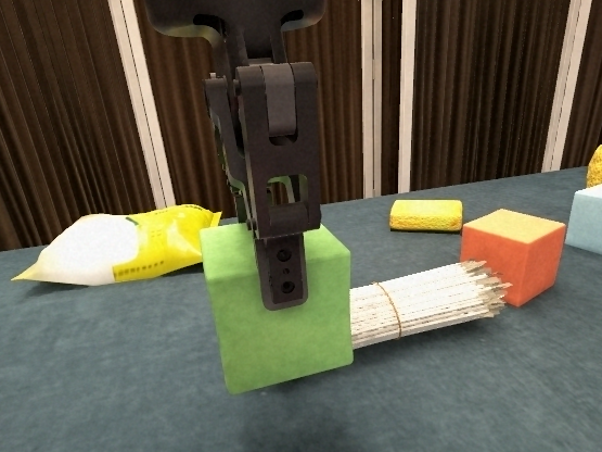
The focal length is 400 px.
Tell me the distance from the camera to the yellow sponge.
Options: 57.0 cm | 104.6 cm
57.0 cm
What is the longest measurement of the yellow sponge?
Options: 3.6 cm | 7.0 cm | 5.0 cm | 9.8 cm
9.8 cm
